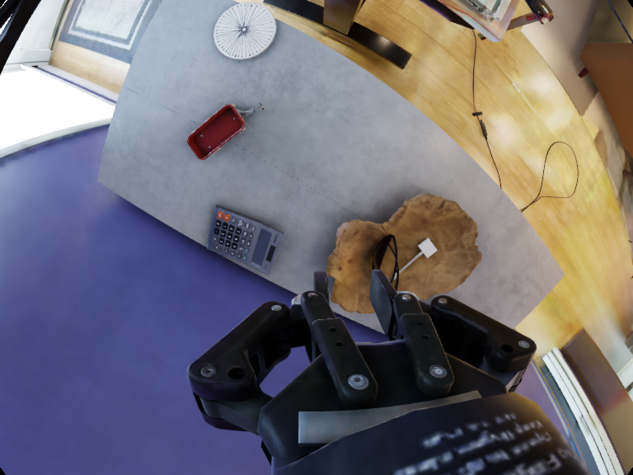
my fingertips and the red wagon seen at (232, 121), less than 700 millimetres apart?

Yes.

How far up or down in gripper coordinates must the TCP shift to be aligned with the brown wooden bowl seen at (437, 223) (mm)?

Down: 20 millimetres.

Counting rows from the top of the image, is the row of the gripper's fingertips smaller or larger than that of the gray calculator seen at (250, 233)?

Larger.

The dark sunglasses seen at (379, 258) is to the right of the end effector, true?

Yes.

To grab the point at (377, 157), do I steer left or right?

Right.

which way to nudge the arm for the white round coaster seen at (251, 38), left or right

Left.

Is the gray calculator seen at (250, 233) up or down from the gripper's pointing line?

Down.

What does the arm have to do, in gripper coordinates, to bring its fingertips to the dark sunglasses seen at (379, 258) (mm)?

Right: 106 millimetres, then down: 85 millimetres, then forward: 288 millimetres.

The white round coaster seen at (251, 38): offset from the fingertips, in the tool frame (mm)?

Left: 112 millimetres, then up: 293 millimetres, then forward: 256 millimetres.

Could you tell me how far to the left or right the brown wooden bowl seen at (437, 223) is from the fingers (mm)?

Right: 217 millimetres.

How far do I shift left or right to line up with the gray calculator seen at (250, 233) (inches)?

Left: 5.1 inches.

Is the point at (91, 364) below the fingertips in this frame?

Yes.

